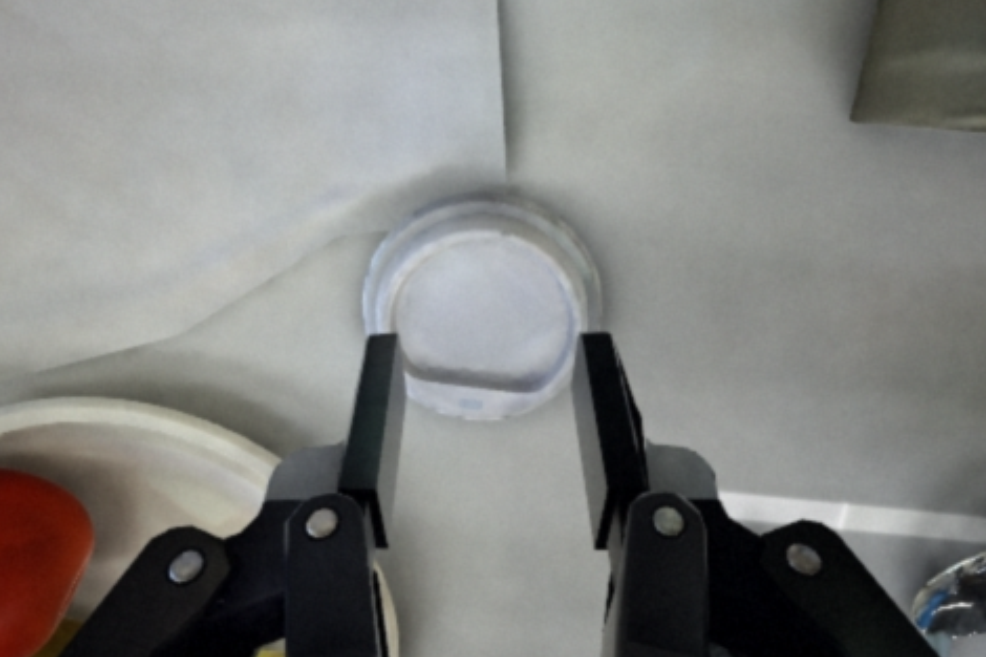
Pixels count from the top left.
| left or right from the gripper to the silver spoon at (947, 620) | right |
| the point at (139, 17) horizontal side vs hand | left |
| TCP to the white plastic lid at (502, 345) along tool axis (centimetres) | 7.1 |
| left or right from the gripper to the point at (817, 158) | right |
| fingertip-to-white plastic lid at (502, 345) lateral offset (centimetres) | right by 0.5 |
| the silver spoon at (947, 620) forward offset from the jaw tips along the tool axis (centimetres) | 2.5 |
